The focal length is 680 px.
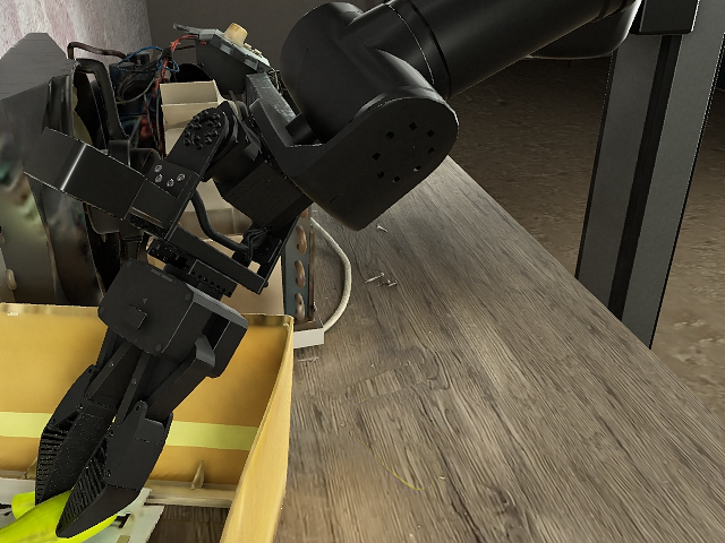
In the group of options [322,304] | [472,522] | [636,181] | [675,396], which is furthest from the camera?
[636,181]

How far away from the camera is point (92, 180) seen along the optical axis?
35.3cm

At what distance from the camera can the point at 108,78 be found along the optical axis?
76.2cm

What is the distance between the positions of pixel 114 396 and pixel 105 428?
0.075 feet

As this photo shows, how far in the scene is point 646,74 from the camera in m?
1.019

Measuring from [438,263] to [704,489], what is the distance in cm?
46.2

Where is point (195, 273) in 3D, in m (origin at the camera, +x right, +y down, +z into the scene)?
(-0.105, 0.001, 0.423)

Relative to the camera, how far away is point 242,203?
1.469ft

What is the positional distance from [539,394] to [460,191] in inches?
22.48

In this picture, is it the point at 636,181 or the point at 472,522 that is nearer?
the point at 472,522

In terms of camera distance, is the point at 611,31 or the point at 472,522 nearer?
the point at 472,522

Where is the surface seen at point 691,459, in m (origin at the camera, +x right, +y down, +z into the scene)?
(0.297, 0.170, 0.610)

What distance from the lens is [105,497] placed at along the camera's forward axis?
0.403 m

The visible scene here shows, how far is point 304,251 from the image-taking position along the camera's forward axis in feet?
2.275

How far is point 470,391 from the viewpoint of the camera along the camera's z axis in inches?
27.41

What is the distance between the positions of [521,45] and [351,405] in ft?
1.264

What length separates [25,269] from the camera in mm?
638

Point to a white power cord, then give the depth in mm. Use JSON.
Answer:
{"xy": [347, 292], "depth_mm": 865}
